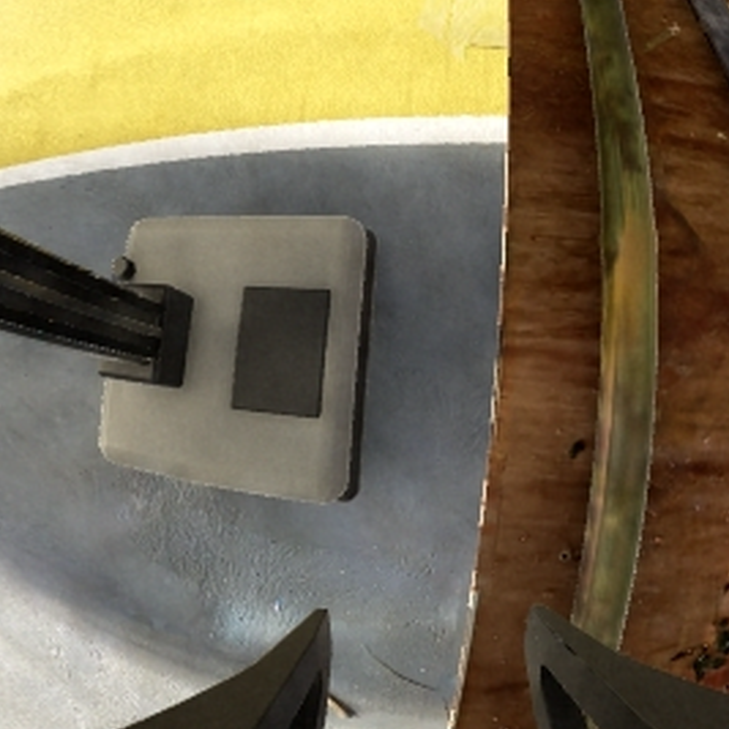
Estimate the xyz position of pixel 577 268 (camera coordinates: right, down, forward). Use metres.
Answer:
(0.104, -0.045, 0.223)

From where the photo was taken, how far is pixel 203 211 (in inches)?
41.07

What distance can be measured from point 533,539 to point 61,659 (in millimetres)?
1398

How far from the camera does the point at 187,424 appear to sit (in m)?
0.785

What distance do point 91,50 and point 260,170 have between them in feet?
2.940

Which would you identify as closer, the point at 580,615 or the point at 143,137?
the point at 580,615

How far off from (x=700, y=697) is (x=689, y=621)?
0.692 ft

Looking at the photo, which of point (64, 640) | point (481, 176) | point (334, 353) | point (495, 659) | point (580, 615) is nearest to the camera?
point (580, 615)

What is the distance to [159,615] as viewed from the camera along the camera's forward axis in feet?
3.170

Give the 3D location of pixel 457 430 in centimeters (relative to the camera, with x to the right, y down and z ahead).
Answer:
(16.9, 12.3, 89.9)

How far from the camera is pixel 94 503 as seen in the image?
102.1cm

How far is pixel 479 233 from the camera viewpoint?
36.50 inches

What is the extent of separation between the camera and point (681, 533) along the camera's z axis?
0.201 m

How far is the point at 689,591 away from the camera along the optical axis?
0.196 meters

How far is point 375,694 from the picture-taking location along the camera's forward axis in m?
0.870

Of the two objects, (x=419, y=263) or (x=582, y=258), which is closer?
(x=582, y=258)

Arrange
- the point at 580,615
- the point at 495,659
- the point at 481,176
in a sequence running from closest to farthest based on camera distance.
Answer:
the point at 580,615 < the point at 495,659 < the point at 481,176

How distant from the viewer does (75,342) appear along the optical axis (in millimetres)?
543

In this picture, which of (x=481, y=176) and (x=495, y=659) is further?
(x=481, y=176)

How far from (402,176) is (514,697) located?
946mm

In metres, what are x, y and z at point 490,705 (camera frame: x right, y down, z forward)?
(0.059, 0.179, 0.209)

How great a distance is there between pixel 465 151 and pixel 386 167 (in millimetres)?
172

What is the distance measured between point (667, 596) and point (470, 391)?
708 mm
